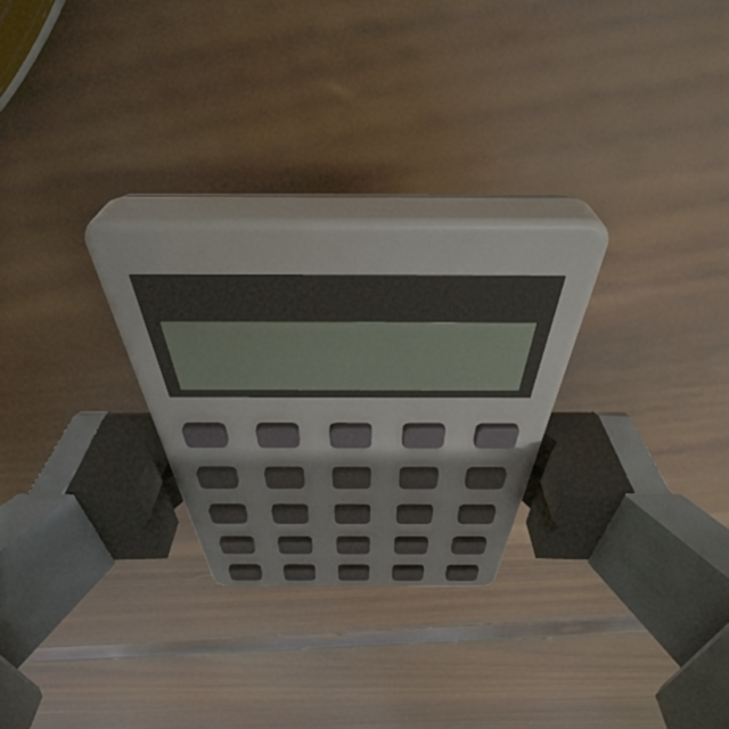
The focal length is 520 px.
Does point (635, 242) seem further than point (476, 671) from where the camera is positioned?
No

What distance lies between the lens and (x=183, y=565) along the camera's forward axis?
0.666 feet

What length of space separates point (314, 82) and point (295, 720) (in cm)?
35.6

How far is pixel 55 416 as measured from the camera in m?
0.15

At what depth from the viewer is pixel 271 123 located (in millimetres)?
98

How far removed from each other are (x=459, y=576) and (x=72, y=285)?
107 mm

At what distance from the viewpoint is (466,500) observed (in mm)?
88

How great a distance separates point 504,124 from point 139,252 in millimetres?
73

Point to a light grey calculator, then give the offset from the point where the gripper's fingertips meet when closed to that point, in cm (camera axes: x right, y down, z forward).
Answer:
[355,410], offset (0.1, -0.5, -1.6)

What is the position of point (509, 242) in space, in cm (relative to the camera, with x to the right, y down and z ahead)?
(1.6, -1.3, 5.7)

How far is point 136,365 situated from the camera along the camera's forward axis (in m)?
0.07

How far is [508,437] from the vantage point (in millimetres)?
76

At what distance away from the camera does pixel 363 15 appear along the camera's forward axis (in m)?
0.09

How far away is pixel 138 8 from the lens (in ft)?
0.28

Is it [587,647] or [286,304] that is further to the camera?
[587,647]

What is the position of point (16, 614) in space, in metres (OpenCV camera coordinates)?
(-0.045, 0.033, 0.068)

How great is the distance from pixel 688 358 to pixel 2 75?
155mm

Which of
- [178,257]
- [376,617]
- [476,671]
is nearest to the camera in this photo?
[178,257]
